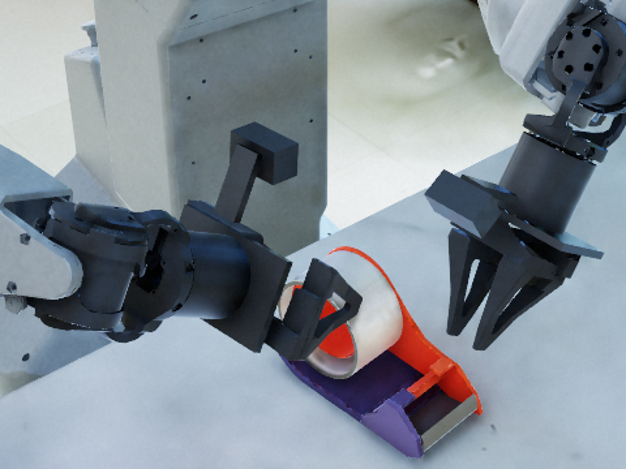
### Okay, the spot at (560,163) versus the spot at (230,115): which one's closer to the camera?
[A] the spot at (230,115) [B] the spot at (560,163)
B

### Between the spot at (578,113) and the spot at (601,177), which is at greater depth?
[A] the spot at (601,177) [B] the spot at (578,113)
A

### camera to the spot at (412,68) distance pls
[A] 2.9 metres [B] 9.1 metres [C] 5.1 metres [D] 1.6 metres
A

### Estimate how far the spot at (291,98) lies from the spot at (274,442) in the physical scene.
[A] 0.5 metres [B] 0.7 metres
A

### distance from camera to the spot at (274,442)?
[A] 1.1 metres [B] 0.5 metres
A

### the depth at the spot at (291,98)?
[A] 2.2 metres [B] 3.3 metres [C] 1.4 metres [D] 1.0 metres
C

